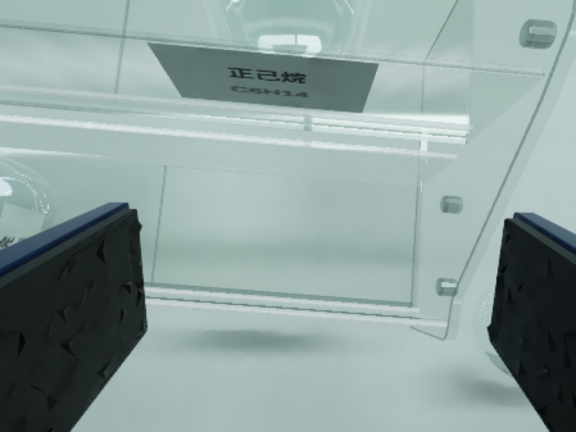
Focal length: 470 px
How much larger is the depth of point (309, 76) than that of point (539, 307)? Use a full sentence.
Relative to the camera, point (309, 76) is deeper than point (539, 307) by 0.036 metres.
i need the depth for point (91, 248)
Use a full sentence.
The distance between the lens and point (91, 248) is 0.071 metres.
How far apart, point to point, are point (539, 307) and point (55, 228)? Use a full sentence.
Measured in 3D, the distance from point (539, 307) to point (55, 228) is 0.073 metres.
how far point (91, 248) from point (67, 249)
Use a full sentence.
The straight-line distance between point (91, 248) and point (67, 249) is 0.006 metres.
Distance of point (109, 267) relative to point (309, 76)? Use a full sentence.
From point (309, 76) to point (109, 267) it is 0.058 metres.
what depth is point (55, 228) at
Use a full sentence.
From the lens, point (55, 228) is about 0.073 metres away.
